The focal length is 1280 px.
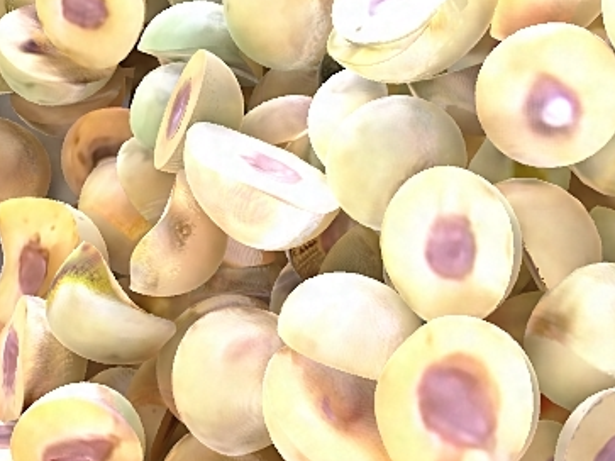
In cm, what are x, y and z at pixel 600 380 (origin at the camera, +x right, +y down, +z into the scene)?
(11.6, 6.0, 50.4)

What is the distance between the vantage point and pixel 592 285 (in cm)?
50.8

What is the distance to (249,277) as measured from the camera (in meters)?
0.639

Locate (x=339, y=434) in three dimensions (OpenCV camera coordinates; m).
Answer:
(0.013, 0.082, 0.514)

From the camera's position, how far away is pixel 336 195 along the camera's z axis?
1.835ft

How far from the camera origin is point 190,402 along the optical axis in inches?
21.85

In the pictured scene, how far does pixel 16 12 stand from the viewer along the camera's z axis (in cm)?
74.8

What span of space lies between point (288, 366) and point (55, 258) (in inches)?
7.49

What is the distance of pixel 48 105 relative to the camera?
0.759m

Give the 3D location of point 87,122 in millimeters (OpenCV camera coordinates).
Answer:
(-123, -60, 727)

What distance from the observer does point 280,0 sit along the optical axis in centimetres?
63.6

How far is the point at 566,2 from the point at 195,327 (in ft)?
0.698

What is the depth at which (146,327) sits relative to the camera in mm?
609

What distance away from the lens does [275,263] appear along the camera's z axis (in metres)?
0.660
